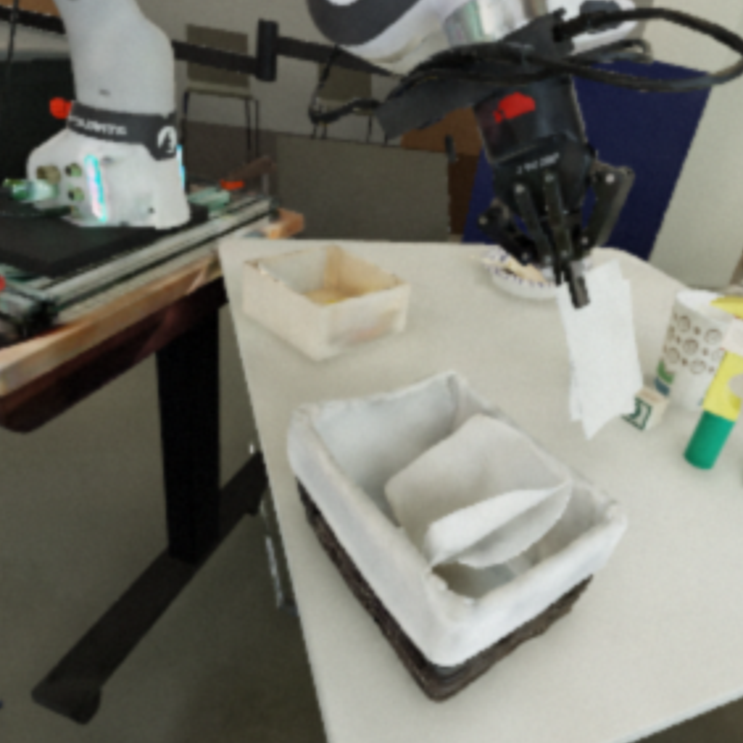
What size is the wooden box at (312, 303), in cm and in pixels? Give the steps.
Actual size: about 18.2 cm
Endpoints: (250, 316), (410, 284)
Apparent size = sqrt((410 - 250)^2 + (316 - 284)^2) = 163 px
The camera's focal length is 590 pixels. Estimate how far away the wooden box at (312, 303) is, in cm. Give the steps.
Depth = focal length * actual size / apparent size = 590 * 18.2 / 163 = 65.9 cm
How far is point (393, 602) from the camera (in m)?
0.311
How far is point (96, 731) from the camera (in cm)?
91.5
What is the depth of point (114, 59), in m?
0.662
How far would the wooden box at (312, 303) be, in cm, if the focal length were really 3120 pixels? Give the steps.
Depth = focal length * actual size / apparent size = 3120 * 18.2 / 163 = 348.4 cm
